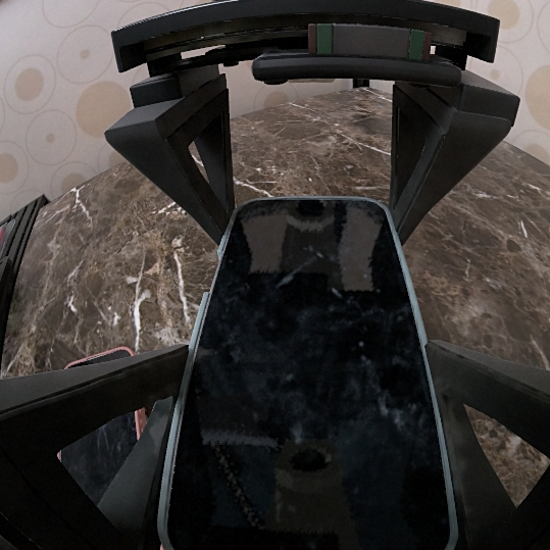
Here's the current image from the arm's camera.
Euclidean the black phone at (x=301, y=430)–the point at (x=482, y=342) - 6.0 in
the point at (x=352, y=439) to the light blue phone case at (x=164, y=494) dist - 2.0 in
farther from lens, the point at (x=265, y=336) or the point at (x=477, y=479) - The point at (x=265, y=336)
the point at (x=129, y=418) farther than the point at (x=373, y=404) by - 3.3 in
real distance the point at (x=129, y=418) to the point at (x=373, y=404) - 6.0 in
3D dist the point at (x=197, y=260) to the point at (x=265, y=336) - 7.0 in
